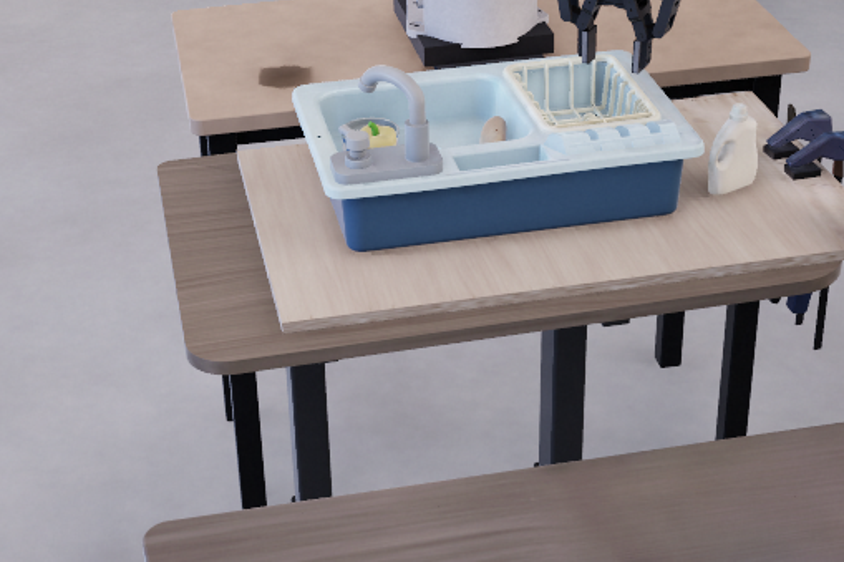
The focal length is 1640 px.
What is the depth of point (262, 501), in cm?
237.2
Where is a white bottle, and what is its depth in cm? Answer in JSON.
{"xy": [740, 159], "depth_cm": 174.1}
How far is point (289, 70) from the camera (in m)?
2.137
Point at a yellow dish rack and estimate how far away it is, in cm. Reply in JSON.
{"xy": [645, 108], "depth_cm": 174.5}
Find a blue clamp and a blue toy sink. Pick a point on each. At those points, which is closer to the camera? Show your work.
Blue clamp: at (776, 146), depth ≈ 181.7 cm
Blue toy sink: at (373, 201), depth ≈ 164.8 cm
Depths: 164.8 < 181.7
Closer: blue toy sink
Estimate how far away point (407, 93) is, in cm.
162.0
